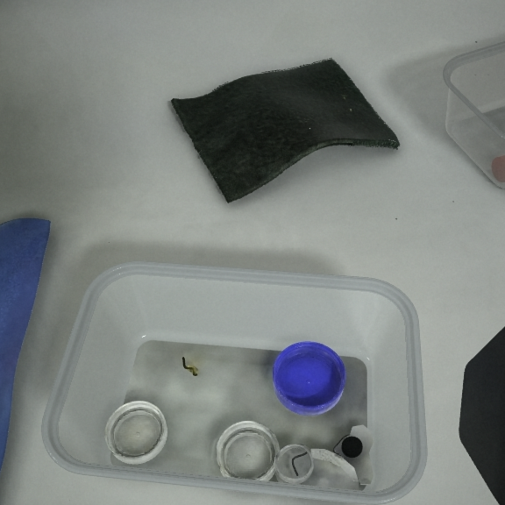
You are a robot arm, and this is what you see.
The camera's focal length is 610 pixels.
Q: Would you need to slide right to line up with the blue round lid at [323, 373]?
A: Yep
Q: Would you need to slide right to line up with the white cap at [141, 423]?
A: Nope
Q: Would you need to slide right to line up with the dark green cloth at [321, 113]?
A: Yep
Q: Would you need to slide right to line up with the surface at [292, 376]?
A: Yep
Q: Would you need to slide right to line up with the surface at [182, 251]?
A: Nope
